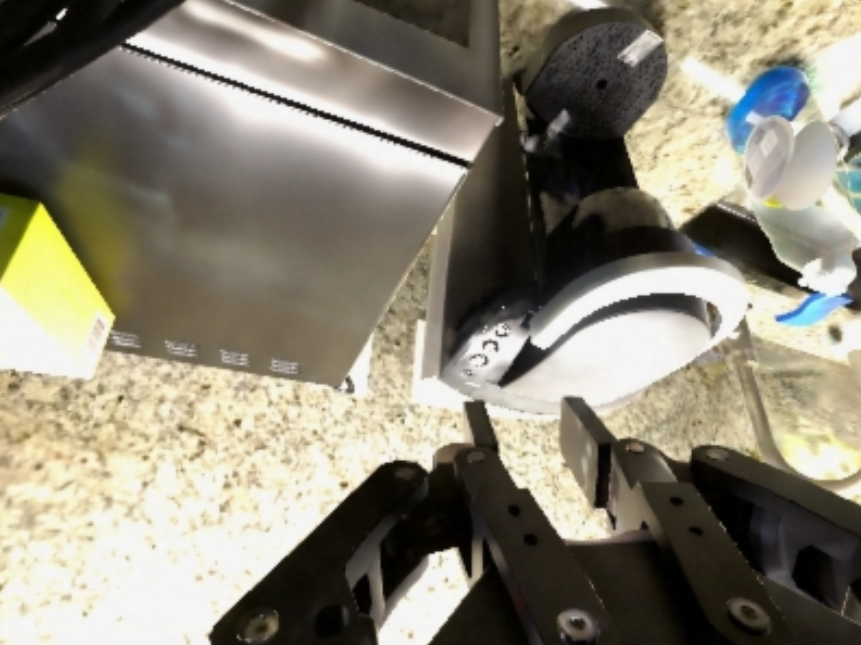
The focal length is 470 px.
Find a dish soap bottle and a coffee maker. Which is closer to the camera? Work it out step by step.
Dish soap bottle: at (790, 168), depth ≈ 43.1 cm
Coffee maker: at (579, 300), depth ≈ 30.1 cm
Depths: 30.1 < 43.1
Closer to the camera: coffee maker
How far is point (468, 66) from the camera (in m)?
0.190
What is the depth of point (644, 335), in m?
0.318
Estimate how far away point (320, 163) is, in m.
0.210
